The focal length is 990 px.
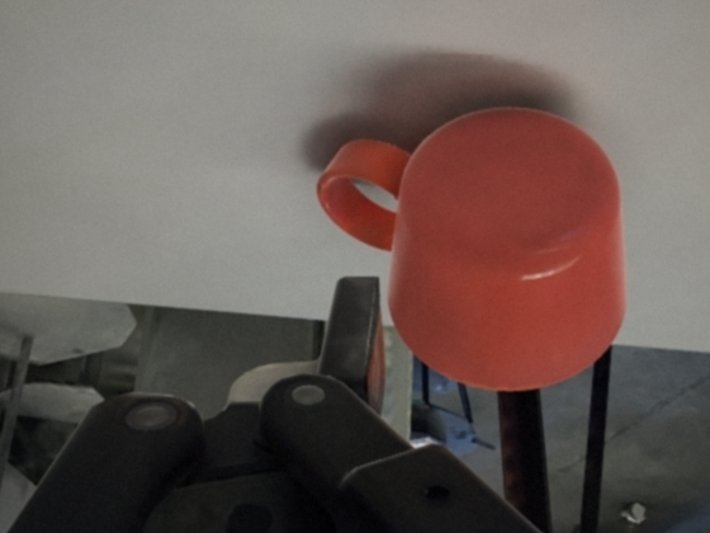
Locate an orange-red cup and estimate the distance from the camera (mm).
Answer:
(463,273), 200 mm

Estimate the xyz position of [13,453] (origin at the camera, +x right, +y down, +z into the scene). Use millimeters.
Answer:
(-548, 300, 1601)

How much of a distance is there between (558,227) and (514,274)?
0.01m

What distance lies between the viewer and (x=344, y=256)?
0.951 feet

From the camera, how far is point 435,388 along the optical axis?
1.81m

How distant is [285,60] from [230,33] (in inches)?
0.53

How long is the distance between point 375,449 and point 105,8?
12.7 centimetres

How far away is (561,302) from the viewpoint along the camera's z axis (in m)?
0.20

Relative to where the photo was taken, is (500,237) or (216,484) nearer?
(216,484)

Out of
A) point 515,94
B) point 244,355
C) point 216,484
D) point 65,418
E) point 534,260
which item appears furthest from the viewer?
point 65,418

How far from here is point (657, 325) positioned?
1.064 ft

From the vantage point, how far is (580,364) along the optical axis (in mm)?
221

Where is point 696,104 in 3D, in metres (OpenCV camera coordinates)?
(0.077, -0.036, 0.219)

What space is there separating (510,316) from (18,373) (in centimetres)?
112.4

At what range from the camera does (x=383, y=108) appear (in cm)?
22.5

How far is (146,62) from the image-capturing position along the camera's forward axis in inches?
8.43

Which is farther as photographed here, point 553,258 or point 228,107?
point 228,107

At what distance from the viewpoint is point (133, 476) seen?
0.346 feet
